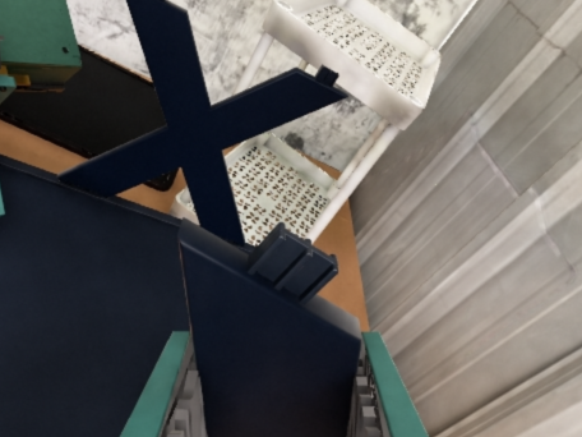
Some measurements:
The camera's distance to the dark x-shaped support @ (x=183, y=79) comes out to 308 millimeters.
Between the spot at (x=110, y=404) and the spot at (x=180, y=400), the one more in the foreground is the spot at (x=180, y=400).
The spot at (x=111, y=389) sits 274 millimeters from the camera.
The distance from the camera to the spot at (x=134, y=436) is 78 millimeters.
